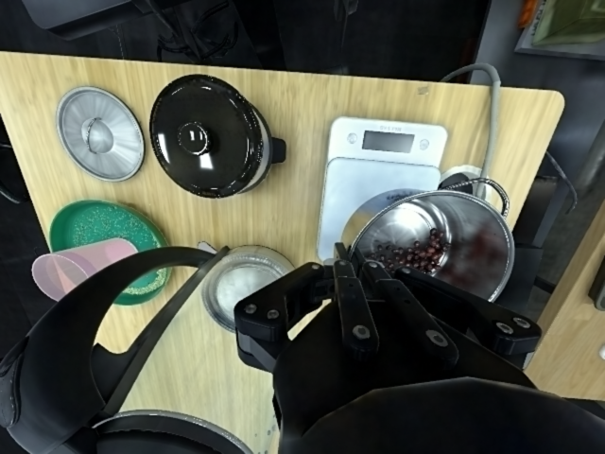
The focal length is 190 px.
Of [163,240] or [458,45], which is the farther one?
[458,45]

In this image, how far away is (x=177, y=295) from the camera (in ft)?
0.641

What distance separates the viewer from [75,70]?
24.7cm

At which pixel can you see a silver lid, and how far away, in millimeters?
[105,135], 267 millimeters

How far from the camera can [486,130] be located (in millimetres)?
252

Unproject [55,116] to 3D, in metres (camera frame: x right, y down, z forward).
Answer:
(-0.345, -0.154, 0.265)

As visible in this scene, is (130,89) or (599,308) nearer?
(130,89)

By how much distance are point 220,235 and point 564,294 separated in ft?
2.454

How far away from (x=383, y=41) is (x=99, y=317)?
1.269 m

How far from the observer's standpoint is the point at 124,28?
878 millimetres

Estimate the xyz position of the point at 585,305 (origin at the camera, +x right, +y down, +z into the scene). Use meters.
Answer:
(0.636, 0.175, 0.426)

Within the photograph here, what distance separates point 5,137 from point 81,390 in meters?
1.864

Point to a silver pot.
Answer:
(482, 224)

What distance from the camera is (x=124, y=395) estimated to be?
0.123 m

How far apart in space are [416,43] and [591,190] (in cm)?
122.8

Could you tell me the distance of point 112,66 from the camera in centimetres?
24.5

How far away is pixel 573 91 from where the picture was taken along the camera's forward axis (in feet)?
2.577

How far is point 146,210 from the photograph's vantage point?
0.301 m

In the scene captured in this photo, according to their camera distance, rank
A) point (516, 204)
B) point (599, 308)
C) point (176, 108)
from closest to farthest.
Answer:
point (176, 108) < point (516, 204) < point (599, 308)

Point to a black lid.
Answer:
(184, 129)
